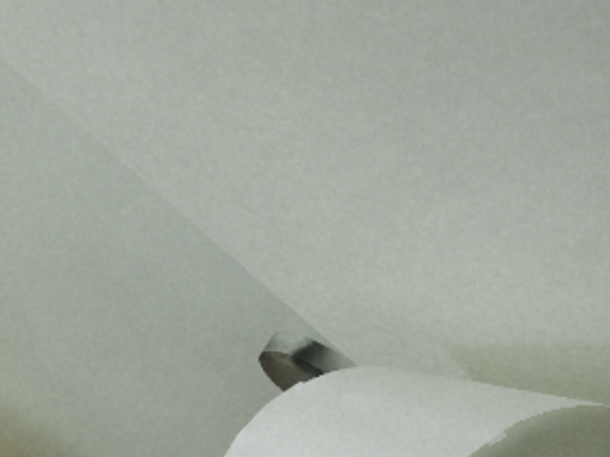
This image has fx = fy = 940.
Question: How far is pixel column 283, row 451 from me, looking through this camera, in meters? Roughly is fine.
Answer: About 0.24 metres

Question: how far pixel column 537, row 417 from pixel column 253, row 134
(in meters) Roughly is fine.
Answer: About 0.11 metres

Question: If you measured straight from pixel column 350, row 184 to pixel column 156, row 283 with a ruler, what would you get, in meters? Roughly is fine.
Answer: About 0.17 metres

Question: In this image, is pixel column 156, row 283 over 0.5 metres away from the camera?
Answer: Nope

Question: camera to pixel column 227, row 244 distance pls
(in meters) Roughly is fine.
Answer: About 0.33 metres

